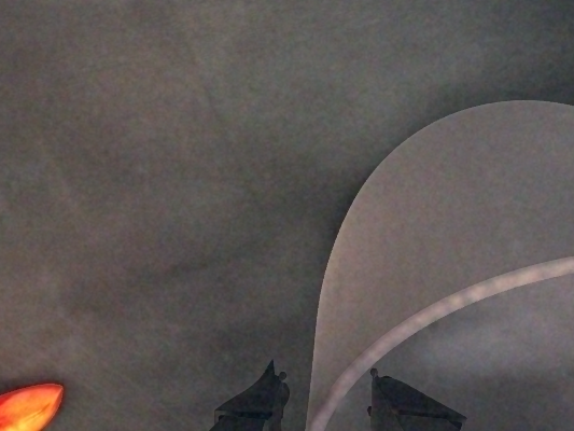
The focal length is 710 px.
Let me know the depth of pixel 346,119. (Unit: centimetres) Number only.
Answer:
23.0
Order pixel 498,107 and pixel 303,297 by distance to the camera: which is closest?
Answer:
pixel 498,107
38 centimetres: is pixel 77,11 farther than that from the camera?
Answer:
No
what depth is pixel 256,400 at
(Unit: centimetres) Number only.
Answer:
15.9
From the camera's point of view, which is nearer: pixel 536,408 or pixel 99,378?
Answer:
pixel 536,408
